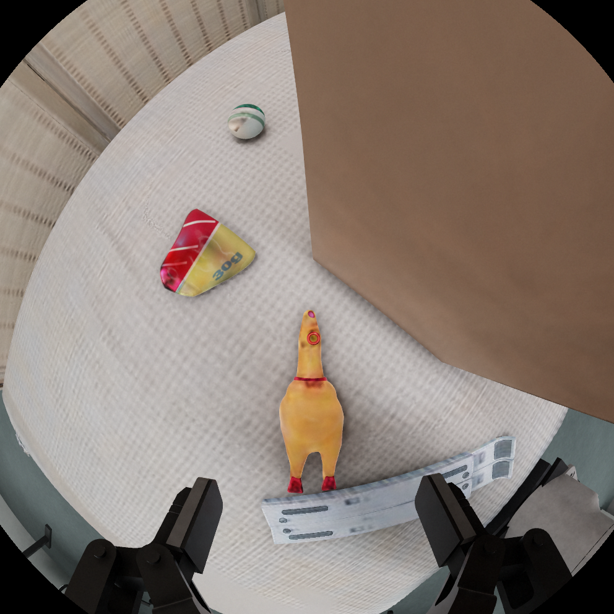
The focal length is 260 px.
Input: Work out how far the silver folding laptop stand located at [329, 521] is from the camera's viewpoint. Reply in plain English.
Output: The estimated depth of the silver folding laptop stand located at [329, 521] from the camera is 0.195 metres.
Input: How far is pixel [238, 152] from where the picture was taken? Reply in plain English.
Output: The camera sees pixel [238, 152] at a depth of 0.227 metres.
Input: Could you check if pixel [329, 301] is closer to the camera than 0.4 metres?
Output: yes
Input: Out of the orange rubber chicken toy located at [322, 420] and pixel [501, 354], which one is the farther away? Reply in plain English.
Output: Given the orange rubber chicken toy located at [322, 420] and pixel [501, 354], the farther one from the lens is the orange rubber chicken toy located at [322, 420].
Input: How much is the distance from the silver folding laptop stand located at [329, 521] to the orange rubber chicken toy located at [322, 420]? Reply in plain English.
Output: distance from the silver folding laptop stand located at [329, 521] to the orange rubber chicken toy located at [322, 420] is roughly 0.133 metres
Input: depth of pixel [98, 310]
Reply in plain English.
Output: Pixel [98, 310] appears at a camera distance of 0.220 metres.
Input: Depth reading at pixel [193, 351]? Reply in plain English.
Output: The depth of pixel [193, 351] is 0.217 metres.
